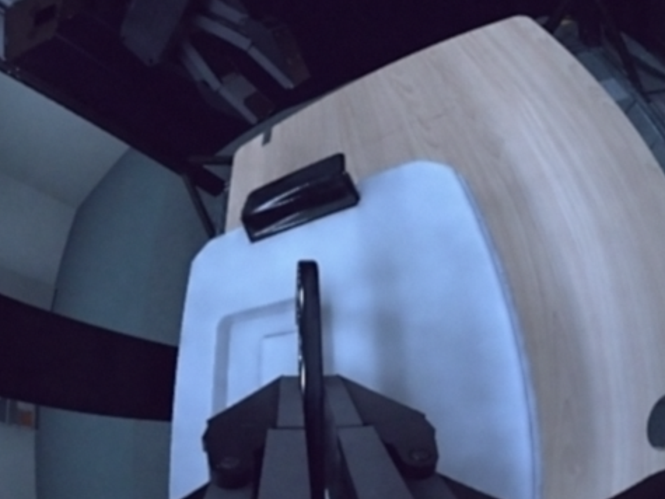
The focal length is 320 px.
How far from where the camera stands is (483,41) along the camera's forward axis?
1.236ft

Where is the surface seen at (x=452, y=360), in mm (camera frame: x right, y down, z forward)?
(45, 39, 106)

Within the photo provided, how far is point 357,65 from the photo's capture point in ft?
4.653

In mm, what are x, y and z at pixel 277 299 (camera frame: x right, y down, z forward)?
(-27, 25, 154)

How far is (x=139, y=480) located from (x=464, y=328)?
6.684 ft

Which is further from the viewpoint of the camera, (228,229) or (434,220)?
(228,229)

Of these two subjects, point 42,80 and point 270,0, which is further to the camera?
point 270,0

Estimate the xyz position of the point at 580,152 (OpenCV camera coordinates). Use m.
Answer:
(0.267, -0.105, 0.259)

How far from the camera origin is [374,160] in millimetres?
399

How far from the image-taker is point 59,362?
12.59 inches

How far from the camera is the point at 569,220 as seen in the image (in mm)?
248

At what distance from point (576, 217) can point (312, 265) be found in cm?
28.1

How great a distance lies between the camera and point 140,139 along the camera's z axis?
4.024 ft

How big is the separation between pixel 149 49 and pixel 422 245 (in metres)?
0.221

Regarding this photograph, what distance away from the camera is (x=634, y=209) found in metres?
0.211

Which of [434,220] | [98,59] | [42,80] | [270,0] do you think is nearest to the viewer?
[434,220]

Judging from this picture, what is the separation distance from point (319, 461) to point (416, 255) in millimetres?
89

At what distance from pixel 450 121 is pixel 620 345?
30.7cm

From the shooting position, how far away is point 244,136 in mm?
1836

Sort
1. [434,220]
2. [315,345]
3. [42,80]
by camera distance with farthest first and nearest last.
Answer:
1. [42,80]
2. [434,220]
3. [315,345]

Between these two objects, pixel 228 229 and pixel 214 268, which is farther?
pixel 228 229

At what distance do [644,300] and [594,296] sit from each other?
55mm

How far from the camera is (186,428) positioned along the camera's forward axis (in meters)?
0.137
